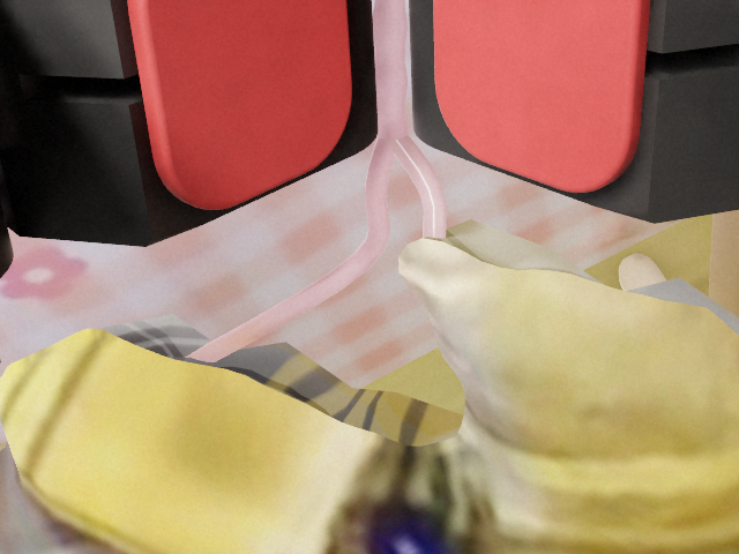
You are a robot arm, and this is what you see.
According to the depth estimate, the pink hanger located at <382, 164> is 156 millimetres from the camera.
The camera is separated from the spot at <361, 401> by 190 millimetres.
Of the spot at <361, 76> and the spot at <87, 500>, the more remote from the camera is the spot at <87, 500>.
